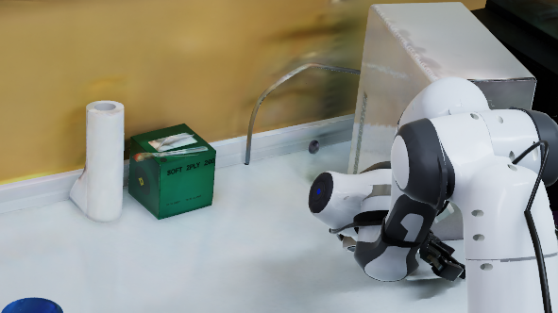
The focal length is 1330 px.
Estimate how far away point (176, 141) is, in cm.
237.9
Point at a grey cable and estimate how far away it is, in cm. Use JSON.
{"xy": [350, 70], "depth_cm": 256.5}
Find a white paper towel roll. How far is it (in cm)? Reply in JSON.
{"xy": [104, 194], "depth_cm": 232.1}
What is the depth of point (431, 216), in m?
1.858
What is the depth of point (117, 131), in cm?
227.6
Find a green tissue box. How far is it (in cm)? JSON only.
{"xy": [158, 174], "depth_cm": 233.6}
